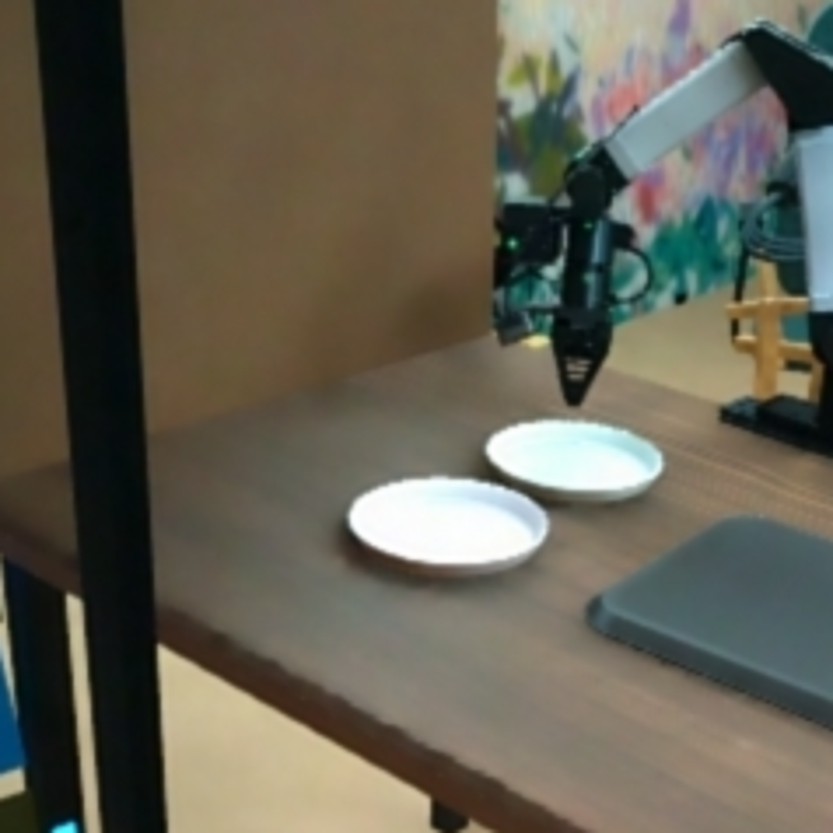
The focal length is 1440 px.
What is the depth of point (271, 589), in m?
1.255
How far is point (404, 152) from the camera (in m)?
1.726
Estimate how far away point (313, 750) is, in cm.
236.9
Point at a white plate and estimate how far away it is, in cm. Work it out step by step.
Location: (523, 456)
Endpoints: (486, 453), (657, 471)
Size in pixels = sqrt((657 - 486)^2 + (471 - 453)^2) = 172 px
Physical size: about 18.3 cm
Distance = focal length * physical size / size in pixels = 1440 * 18.3 / 172 = 153.2 cm
